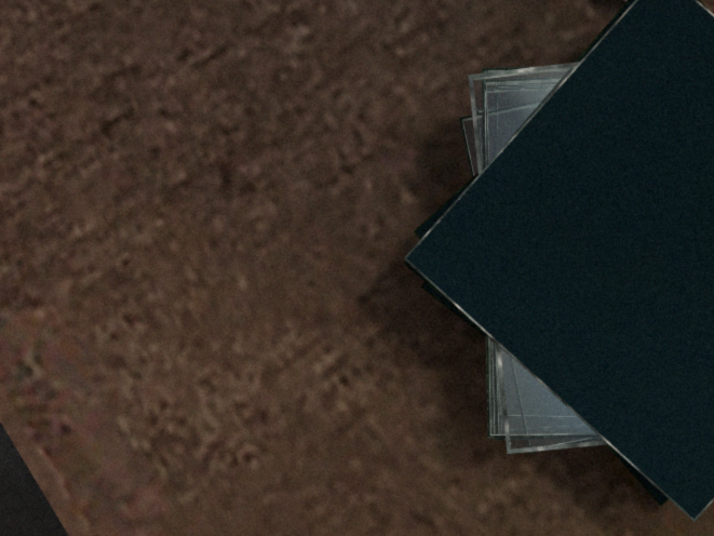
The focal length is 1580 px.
Need depth of the surface at (9, 478) from the camera. -> The distance from the camera to the surface at (9, 478) comes out to 77.6 cm.
How far is the surface at (420, 253) from me, looking through this camera? -> Measured from the camera, the surface at (420, 253) is 35.3 cm away.
Need depth of the surface at (517, 134) from the camera. -> The surface at (517, 134) has a depth from the camera of 35.1 cm.
20 cm — is the surface at (609, 391) closer than that to the camera? -> no
Taking depth into account, what's the distance between the surface at (535, 327) and the surface at (630, 312)? -> The distance of the surface at (535, 327) from the surface at (630, 312) is about 2.1 cm.
